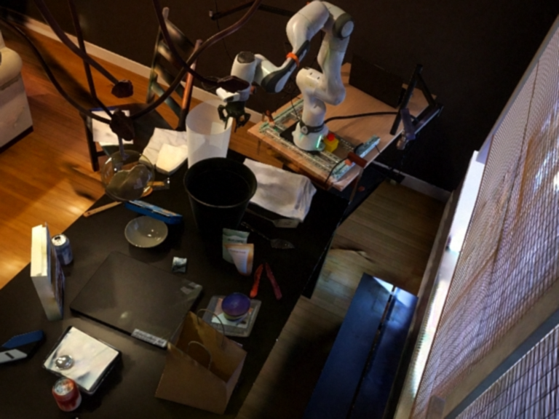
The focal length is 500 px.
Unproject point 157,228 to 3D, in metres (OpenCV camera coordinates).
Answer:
(-0.497, 0.076, 2.036)

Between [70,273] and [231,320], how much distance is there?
2.095 feet

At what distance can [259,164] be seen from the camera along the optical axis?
2.39 meters

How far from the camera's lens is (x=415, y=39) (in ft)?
9.77

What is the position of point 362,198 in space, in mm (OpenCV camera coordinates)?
(558, -71, 3343)

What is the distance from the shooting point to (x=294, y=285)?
1.98m

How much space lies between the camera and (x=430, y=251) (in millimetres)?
3254

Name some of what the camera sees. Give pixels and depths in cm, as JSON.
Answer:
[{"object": "slotted metal utensil", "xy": [283, 222], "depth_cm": 218.3}, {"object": "brown paper bag", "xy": [191, 382], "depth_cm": 151.7}, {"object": "black bin", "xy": [212, 195], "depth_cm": 211.9}, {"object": "black rectangular panel", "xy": [383, 92], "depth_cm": 293.3}, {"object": "black laptop", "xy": [115, 291], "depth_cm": 181.5}]

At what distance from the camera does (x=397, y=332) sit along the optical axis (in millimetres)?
2273

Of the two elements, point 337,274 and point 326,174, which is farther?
point 337,274

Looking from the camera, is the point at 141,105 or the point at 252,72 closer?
the point at 252,72

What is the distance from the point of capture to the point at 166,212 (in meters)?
2.00

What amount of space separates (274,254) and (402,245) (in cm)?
144.0

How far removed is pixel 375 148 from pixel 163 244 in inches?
50.39

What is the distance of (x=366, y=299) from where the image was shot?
2.37 m

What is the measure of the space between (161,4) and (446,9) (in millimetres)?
1974

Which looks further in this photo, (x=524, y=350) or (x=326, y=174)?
(x=326, y=174)

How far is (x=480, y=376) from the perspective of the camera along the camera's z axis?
127.5 centimetres
